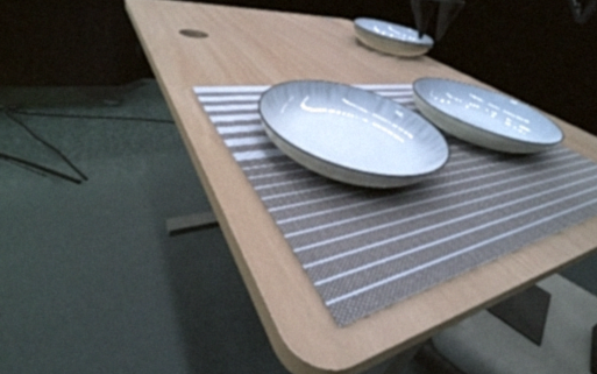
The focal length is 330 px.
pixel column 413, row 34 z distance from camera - 785 mm
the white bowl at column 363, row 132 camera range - 351 mm
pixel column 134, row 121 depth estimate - 1507 mm
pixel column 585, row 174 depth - 403 mm
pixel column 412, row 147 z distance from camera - 340 mm
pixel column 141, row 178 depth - 1215 mm
